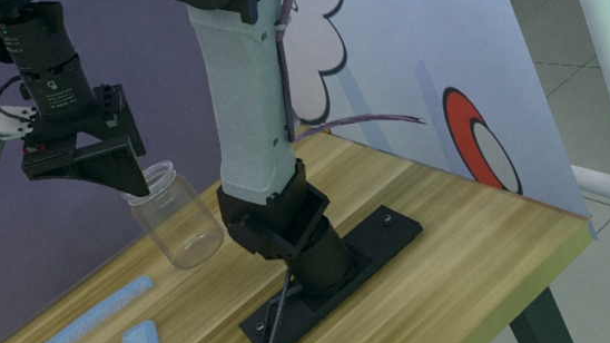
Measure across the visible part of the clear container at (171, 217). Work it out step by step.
Actual span: about 8.1 cm
Edges: (150, 235), (199, 196)
Span in pixels = sqrt((199 - 150)^2 + (235 - 196)^2) = 63 px
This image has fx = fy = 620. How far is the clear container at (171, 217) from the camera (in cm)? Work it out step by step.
Distance from the camera = focal length * actual span / span in pixels = 620 * 8.1 / 63 = 79.7 cm
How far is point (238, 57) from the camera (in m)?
0.470
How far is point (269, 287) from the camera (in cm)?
70.6
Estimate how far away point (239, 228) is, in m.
0.578
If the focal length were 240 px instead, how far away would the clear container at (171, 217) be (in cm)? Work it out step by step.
Distance from the camera = focal length * actual span / span in pixels = 240 * 8.1 / 63 = 30.9 cm
